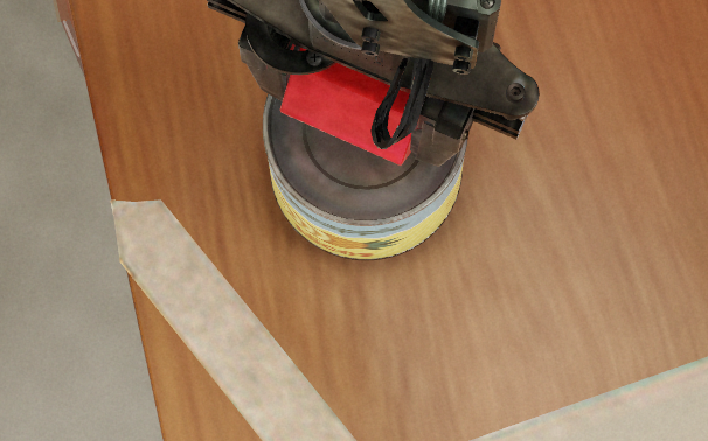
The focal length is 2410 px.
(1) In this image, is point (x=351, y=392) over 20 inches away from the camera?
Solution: yes
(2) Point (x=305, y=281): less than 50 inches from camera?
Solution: yes
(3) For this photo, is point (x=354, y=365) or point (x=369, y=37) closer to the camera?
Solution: Of point (x=354, y=365) and point (x=369, y=37), the shallower in depth is point (x=369, y=37).
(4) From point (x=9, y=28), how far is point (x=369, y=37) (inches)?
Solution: Straight-line distance, point (x=9, y=28) to point (x=369, y=37): 40.8 inches.
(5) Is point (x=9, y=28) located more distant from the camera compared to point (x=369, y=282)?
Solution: yes
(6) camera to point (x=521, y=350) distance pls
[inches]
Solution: The range from the camera to point (x=521, y=350) is 31.9 inches.
